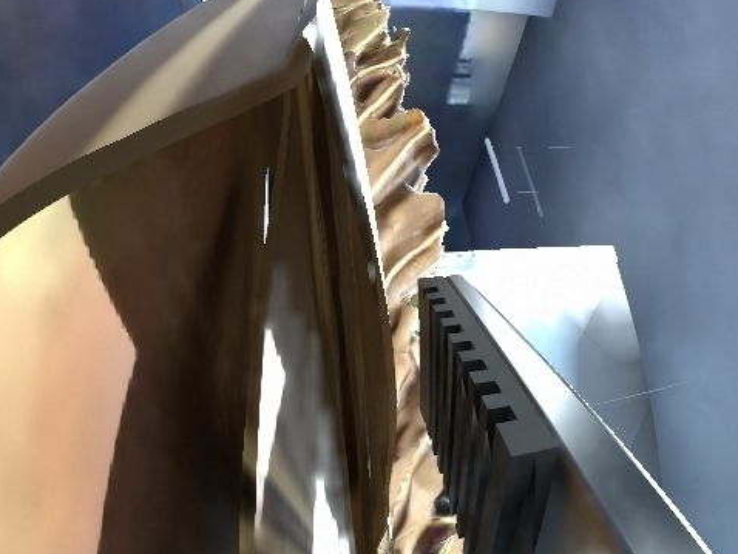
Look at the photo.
Is the brown bag at pixel (142,459) farther from the camera than the point at (434,397), or is it the other way around?
Answer:
point at (434,397)
Measure the straight-line distance from the brown bag at pixel (142,459) to the point at (434,397). [inches] Number only.
Answer:
1.6
Quick one: depth of the point at (426,141)? [inches] Number only.
Answer:
24.2
between the point at (403,463) and the point at (91,238) which is further from camera
Answer:
point at (403,463)
